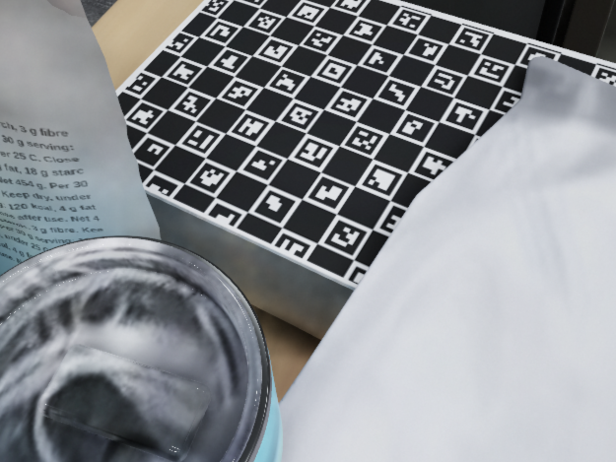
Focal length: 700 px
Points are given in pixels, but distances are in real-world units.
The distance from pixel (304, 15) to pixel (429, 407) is 0.223m.
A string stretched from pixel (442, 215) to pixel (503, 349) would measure 0.056m.
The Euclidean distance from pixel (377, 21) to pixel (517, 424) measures 0.217m.
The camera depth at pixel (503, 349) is 0.237m.
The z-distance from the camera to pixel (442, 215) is 0.266m.
